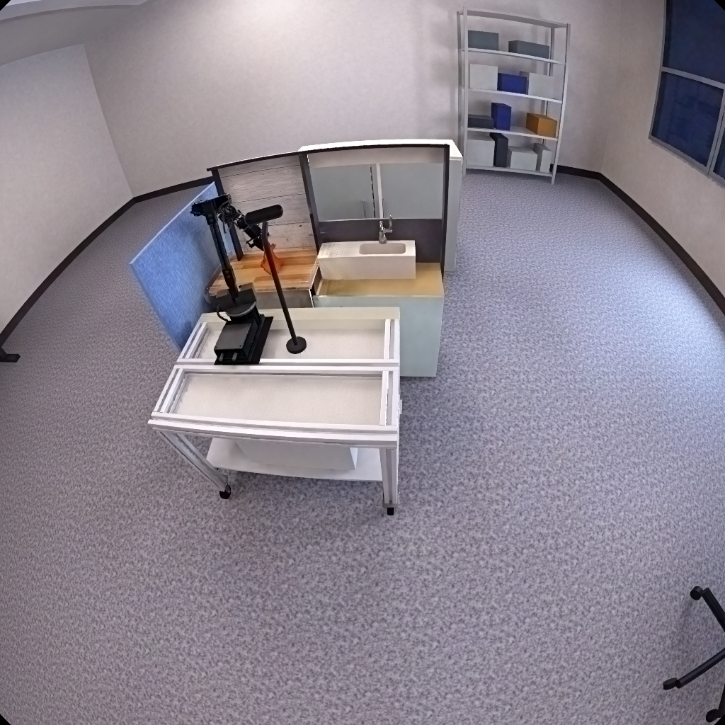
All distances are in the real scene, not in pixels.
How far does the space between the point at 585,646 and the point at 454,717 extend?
48.0 centimetres

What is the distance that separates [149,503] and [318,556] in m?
0.755

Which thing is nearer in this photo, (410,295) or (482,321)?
(410,295)

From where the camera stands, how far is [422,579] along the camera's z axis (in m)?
0.960

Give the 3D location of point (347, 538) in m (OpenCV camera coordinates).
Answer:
(-0.052, 0.596, 1.077)

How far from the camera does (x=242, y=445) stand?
990 mm

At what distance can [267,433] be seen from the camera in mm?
768

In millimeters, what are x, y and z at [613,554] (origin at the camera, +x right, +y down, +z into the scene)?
(902, 690, 886)

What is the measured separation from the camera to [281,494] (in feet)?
3.937

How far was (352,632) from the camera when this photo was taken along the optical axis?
860 millimetres

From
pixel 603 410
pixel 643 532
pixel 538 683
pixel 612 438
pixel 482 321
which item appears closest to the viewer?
pixel 538 683

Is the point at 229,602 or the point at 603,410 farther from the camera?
the point at 603,410

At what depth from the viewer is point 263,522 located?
112.9cm

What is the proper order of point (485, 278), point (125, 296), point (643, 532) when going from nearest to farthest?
point (643, 532), point (485, 278), point (125, 296)

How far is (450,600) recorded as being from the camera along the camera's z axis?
35.47 inches

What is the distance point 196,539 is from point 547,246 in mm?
2678

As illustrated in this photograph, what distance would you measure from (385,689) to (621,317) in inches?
84.08

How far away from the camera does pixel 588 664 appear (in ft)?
2.138

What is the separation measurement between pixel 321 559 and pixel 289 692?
19.30 inches

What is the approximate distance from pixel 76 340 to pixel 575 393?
316.8 centimetres

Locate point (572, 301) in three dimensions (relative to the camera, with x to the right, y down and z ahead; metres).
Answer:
(1.227, -0.358, 1.760)

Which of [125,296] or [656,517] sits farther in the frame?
[125,296]

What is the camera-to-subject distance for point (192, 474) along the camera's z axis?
4.167 ft
